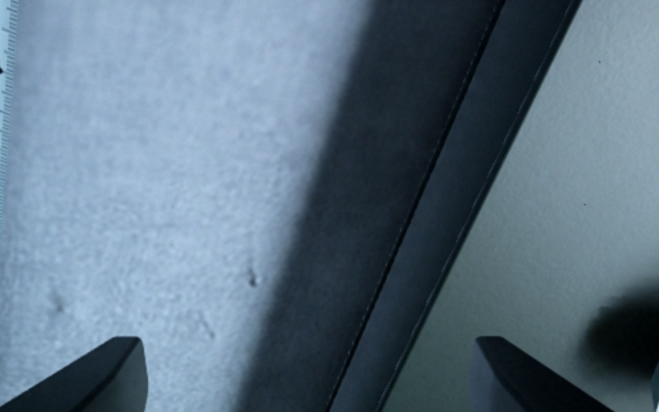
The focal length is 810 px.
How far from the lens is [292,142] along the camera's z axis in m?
0.21

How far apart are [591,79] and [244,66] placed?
79 millimetres

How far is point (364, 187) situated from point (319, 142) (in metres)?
0.02

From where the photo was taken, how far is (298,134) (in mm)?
207

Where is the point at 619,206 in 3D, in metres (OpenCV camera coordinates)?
(0.069, 0.000, 0.192)

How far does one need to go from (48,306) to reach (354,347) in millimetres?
90

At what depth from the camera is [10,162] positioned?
0.20 meters

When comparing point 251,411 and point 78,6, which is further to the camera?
point 251,411

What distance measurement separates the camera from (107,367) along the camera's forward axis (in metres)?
0.10

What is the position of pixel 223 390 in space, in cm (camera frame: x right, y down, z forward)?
(-3.3, 5.8, 25.6)

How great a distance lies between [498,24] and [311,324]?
0.11 metres

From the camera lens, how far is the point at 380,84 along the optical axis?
0.20 meters

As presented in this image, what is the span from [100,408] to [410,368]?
0.13m

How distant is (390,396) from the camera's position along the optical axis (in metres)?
0.22

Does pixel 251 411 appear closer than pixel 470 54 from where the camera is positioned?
No

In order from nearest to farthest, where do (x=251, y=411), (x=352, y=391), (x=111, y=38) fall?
(x=111, y=38) → (x=352, y=391) → (x=251, y=411)

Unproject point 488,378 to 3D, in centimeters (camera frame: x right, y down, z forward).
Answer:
(2.1, 2.2, 10.6)

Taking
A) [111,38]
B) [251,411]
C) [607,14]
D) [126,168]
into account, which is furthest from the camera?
[251,411]

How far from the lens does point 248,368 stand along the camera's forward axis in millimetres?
252

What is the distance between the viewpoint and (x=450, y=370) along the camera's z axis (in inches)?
8.52

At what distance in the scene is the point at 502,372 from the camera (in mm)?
102

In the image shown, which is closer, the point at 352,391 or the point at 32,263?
the point at 32,263

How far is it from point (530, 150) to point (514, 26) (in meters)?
0.03
